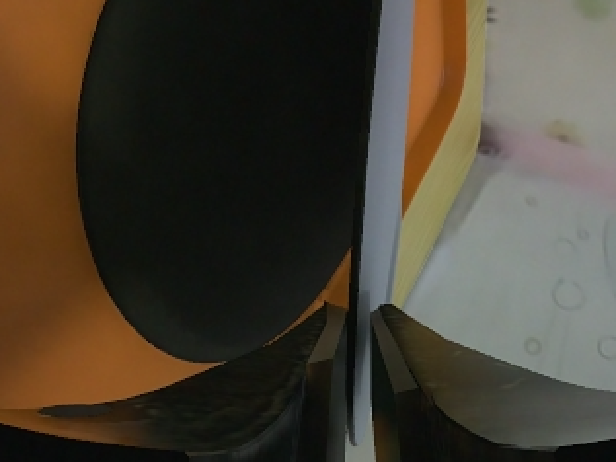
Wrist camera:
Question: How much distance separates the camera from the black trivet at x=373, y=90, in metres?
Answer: 0.07 m, roughly.

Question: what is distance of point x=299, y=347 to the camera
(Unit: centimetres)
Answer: 6 cm from the camera.

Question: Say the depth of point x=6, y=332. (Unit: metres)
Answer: About 0.09 m from the camera.

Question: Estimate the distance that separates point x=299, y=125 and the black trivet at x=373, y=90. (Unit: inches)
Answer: Best guess: 4 in.

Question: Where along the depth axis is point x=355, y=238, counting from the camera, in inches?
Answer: Close to 3 in.

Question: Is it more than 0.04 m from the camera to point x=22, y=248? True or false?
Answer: true

